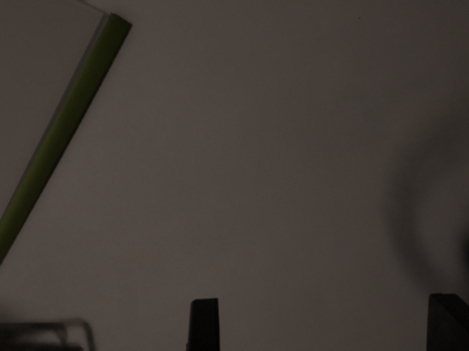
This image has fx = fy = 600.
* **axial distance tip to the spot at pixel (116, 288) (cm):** 23.9
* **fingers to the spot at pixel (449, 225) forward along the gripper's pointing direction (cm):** 23.0
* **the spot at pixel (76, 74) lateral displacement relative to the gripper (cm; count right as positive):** -11.2
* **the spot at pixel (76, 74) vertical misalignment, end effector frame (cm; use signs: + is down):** -6.2
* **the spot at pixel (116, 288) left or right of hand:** left
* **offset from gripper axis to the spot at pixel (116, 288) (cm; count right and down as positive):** -9.5, 8.6
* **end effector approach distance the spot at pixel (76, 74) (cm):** 21.7
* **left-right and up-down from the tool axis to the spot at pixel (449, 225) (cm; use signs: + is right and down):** 12.8, 3.7
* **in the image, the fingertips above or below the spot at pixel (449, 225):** below
